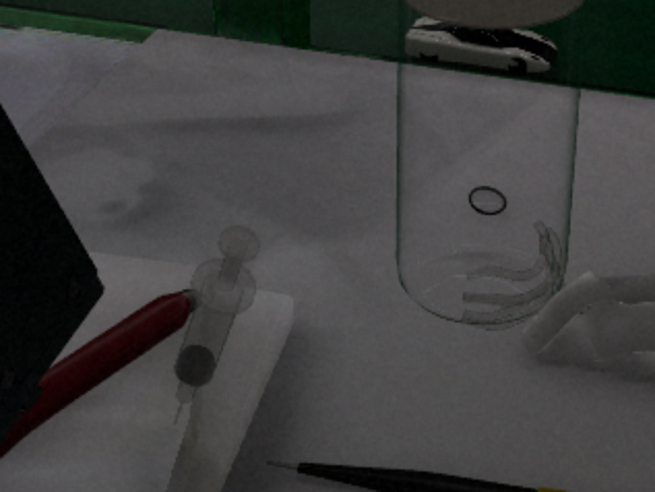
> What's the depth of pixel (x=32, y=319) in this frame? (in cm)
40.1 cm
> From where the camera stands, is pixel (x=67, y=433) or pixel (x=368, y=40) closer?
Pixel (x=67, y=433)
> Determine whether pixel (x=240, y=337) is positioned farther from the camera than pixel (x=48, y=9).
No
